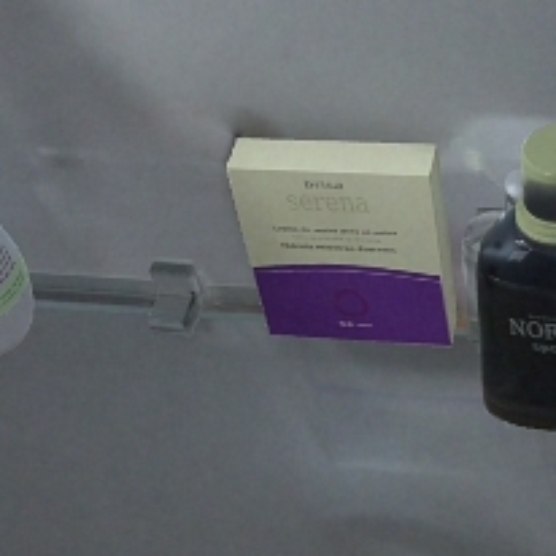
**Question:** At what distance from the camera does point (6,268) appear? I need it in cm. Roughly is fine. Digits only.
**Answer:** 68

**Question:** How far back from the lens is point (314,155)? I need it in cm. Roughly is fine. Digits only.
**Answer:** 60

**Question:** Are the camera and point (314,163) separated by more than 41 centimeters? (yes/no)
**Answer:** yes

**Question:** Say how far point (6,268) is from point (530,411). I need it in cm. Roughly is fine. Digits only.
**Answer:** 26

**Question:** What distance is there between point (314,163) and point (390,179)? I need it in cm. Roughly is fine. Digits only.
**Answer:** 3

